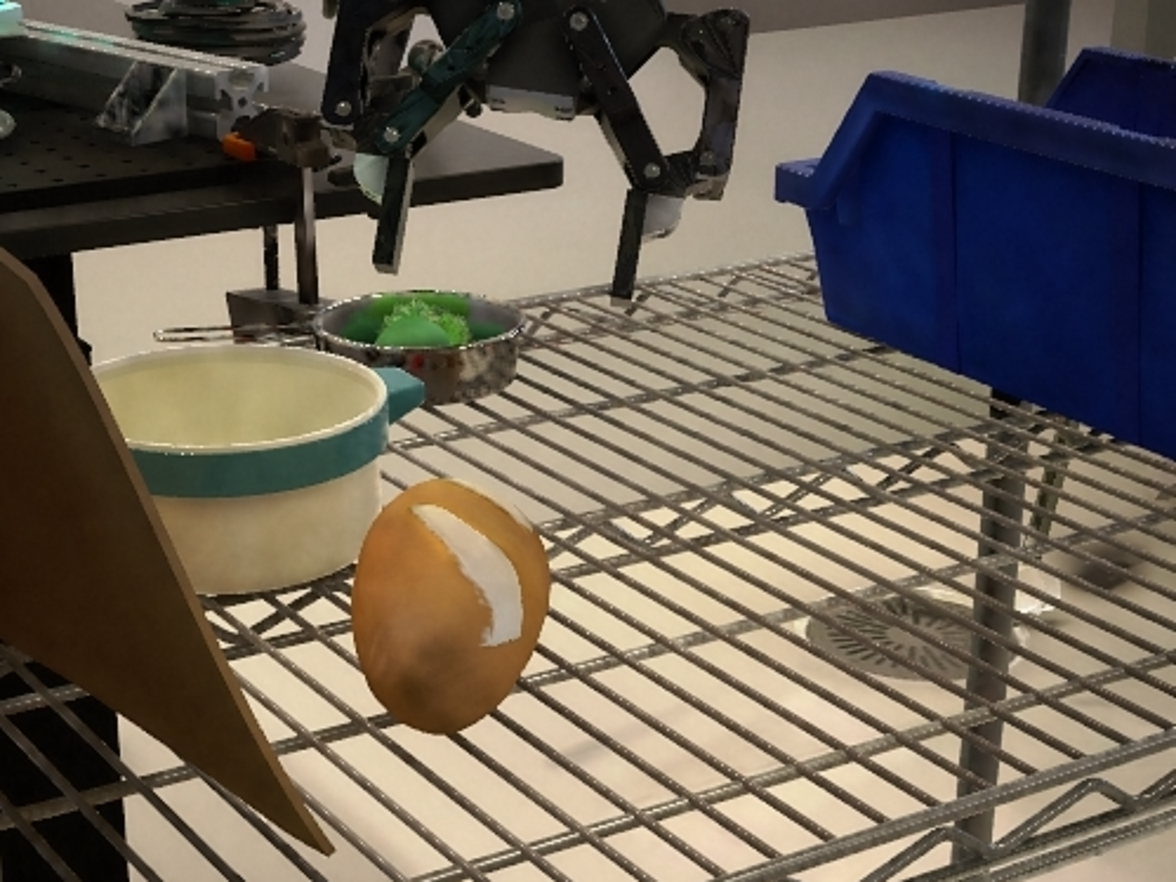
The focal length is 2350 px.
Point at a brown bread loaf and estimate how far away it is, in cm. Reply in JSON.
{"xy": [418, 564], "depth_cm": 74.0}
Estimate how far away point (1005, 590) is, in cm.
143.4
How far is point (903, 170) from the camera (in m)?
1.079
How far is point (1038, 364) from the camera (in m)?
1.033
